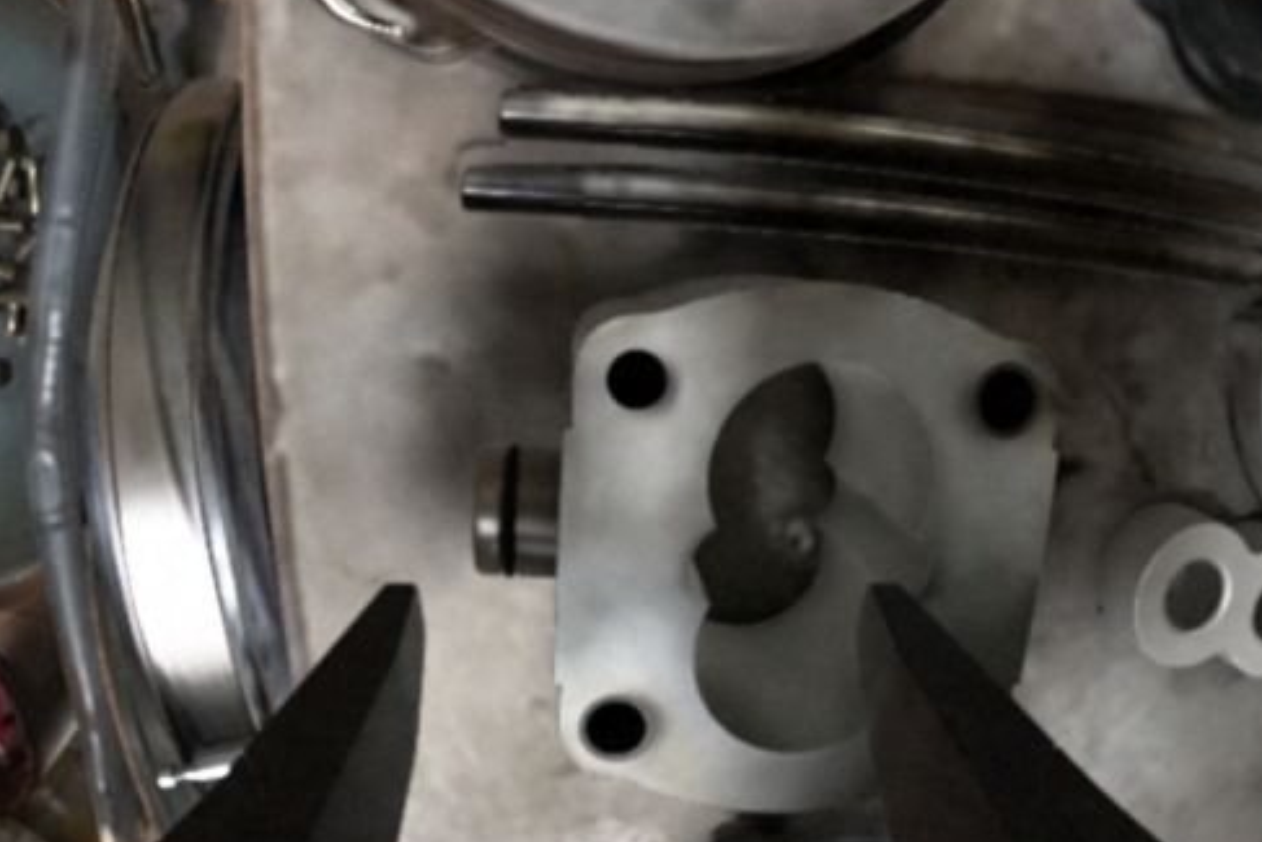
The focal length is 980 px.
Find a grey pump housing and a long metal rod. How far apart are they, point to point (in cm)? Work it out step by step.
Grey pump housing: at (900, 449), depth ≈ 19.0 cm
Long metal rod: at (1175, 250), depth ≈ 21.9 cm
Difference in the image plane ≈ 10.2 cm
Depth difference = 21.9 − 19.0 = 2.9 cm
Straight-line distance = √(difference in the image plane² + depth difference²) = √(10.2² + 2.9²) = 10.6 cm
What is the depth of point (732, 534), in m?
0.246
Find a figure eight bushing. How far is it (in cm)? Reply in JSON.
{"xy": [1234, 604], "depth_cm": 22.9}
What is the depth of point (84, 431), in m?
0.301
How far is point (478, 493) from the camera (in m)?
0.193
